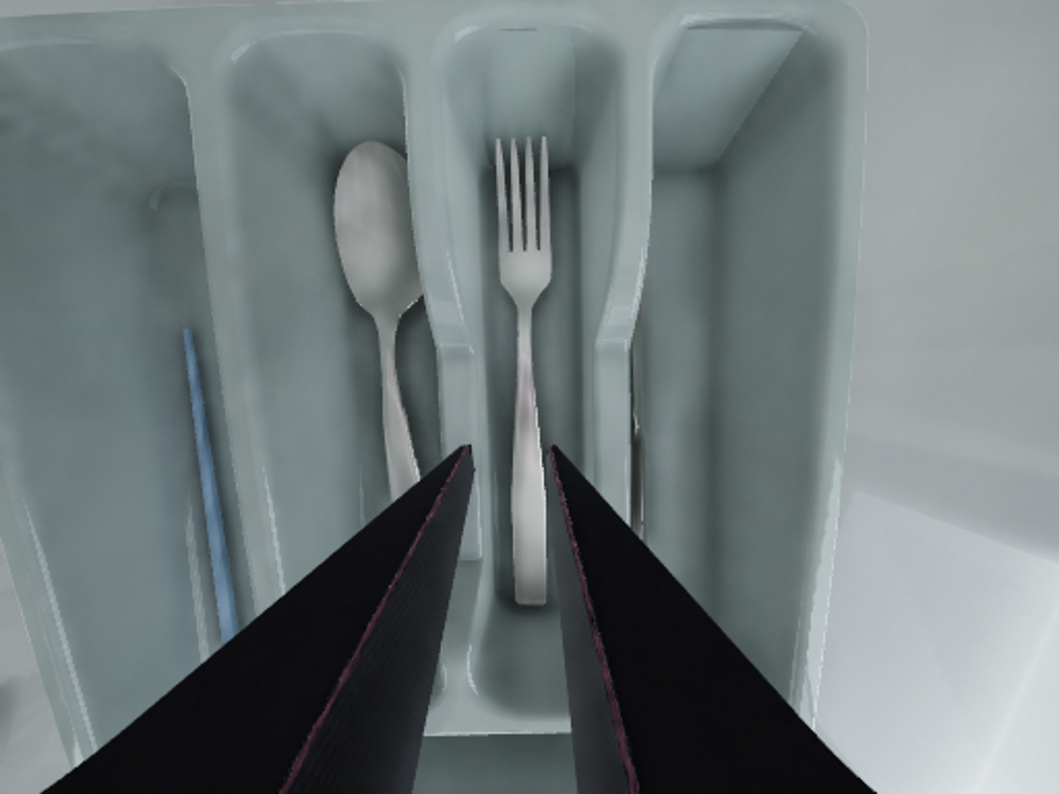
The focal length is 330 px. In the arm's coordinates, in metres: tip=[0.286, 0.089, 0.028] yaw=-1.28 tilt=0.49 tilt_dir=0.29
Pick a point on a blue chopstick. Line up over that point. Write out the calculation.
Blue chopstick: pixel (226, 594)
Spot straight below the gripper: (517, 425)
Error right in the picture ~ -0.143 m
Error up in the picture ~ -0.086 m
Picture right, in the arm's axes = (cos(yaw), sin(yaw)) = (cos(-1.28), sin(-1.28)) = (0.287, -0.958)
Picture up, in the arm's axes = (-sin(yaw), cos(yaw)) = (0.958, 0.287)
Move = error right * picture right + error up * picture up = -0.143 * (0.287, -0.958) + (-0.086) * (0.958, 0.287) = (-0.123, 0.112) m
New position = tip + move = (0.286, 0.089) + (-0.123, 0.112) = (0.163, 0.201) m
Distance to move = sqrt((-0.123)**2 + 0.112**2) = 0.166 m
Lined up before moving (within 0.02 m)? 0.166 >= 0.02, so no
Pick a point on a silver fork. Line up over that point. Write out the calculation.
Silver fork: pixel (534, 276)
Spot straight below the gripper: (517, 425)
Error right in the picture ~ 0.008 m
Error up in the picture ~ 0.068 m
Picture right, in the arm's axes = (cos(yaw), sin(yaw)) = (cos(-1.28), sin(-1.28)) = (0.287, -0.958)
Picture up, in the arm's axes = (-sin(yaw), cos(yaw)) = (0.958, 0.287)
Move = error right * picture right + error up * picture up = 0.008 * (0.287, -0.958) + 0.068 * (0.958, 0.287) = (0.067, 0.012) m
New position = tip + move = (0.286, 0.089) + (0.067, 0.012) = (0.353, 0.101) m
Distance to move = sqrt(0.067**2 + 0.012**2) = 0.068 m
Lined up before moving (within 0.02 m)? 0.068 >= 0.02, so no
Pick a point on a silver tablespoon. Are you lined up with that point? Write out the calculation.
Silver tablespoon: pixel (383, 240)
Spot straight below the gripper: (517, 425)
Error right in the picture ~ -0.061 m
Error up in the picture ~ 0.083 m
Picture right, in the arm's axes = (cos(yaw), sin(yaw)) = (cos(-1.28), sin(-1.28)) = (0.287, -0.958)
Picture up, in the arm's axes = (-sin(yaw), cos(yaw)) = (0.958, 0.287)
Move = error right * picture right + error up * picture up = -0.061 * (0.287, -0.958) + 0.083 * (0.958, 0.287) = (0.062, 0.082) m
New position = tip + move = (0.286, 0.089) + (0.062, 0.082) = (0.348, 0.171) m
Distance to move = sqrt(0.062**2 + 0.082**2) = 0.103 m
Lined up (within 0.02 m)? 0.103 >= 0.02, so no
